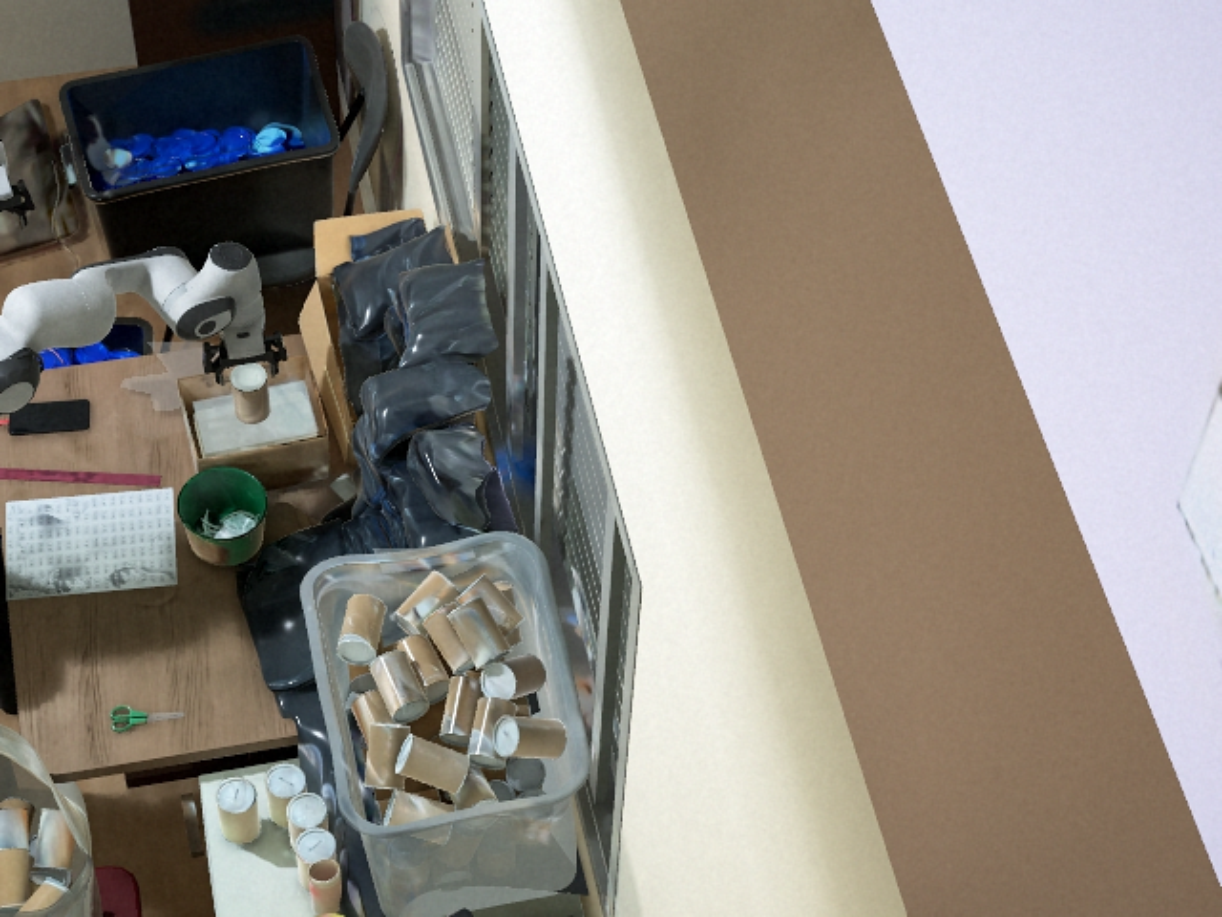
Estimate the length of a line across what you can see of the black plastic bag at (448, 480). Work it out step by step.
Actual span ≈ 12.3 cm
Edge pixels: (420, 487), (492, 471)
Span in pixels = √((492 - 420)² + (487 - 471)²) = 74 px
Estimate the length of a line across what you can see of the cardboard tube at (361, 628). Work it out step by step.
Actual span ≈ 11.7 cm
Edge pixels: (353, 664), (369, 594)
Span in pixels = √((369 - 353)² + (664 - 594)²) = 72 px
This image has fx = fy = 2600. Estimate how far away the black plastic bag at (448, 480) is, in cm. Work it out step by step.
Depth = focal length · actual span / span in pixels = 2600 · 12.3 / 74 = 432.2 cm
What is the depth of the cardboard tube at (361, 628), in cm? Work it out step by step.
Depth = focal length · actual span / span in pixels = 2600 · 11.7 / 72 = 422.5 cm
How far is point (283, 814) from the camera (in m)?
4.356
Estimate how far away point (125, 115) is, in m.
5.508
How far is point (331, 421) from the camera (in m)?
4.825
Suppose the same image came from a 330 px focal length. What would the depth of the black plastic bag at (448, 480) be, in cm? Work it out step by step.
Depth = focal length · actual span / span in pixels = 330 · 12.3 / 74 = 54.9 cm
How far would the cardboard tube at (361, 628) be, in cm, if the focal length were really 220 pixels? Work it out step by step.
Depth = focal length · actual span / span in pixels = 220 · 11.7 / 72 = 35.8 cm
